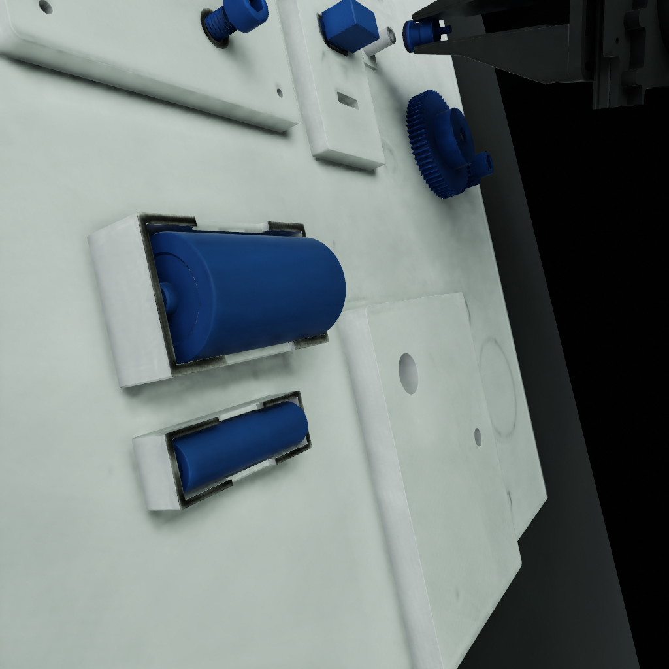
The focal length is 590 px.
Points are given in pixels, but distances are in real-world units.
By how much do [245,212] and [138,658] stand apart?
0.14 m

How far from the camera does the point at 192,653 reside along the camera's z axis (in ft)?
0.50

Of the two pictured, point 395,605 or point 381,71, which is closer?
point 395,605

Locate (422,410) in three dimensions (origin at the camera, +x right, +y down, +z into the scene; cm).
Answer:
(3.8, 3.3, 25.1)

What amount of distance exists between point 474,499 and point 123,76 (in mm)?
227

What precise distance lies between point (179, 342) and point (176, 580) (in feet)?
0.20

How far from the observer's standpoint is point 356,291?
25.1cm

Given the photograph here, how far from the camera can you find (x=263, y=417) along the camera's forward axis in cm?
17.1

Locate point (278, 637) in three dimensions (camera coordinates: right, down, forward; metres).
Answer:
(-0.017, 0.092, 0.177)

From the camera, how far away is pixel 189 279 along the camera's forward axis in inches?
5.47

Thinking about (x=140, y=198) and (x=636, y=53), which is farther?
(x=636, y=53)

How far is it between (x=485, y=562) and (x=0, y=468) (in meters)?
0.22

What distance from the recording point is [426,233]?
32.4 centimetres

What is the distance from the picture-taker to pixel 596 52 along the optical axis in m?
0.23

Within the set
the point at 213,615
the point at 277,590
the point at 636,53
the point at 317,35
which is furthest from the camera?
the point at 317,35

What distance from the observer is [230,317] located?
0.14 meters

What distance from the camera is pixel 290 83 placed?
221mm
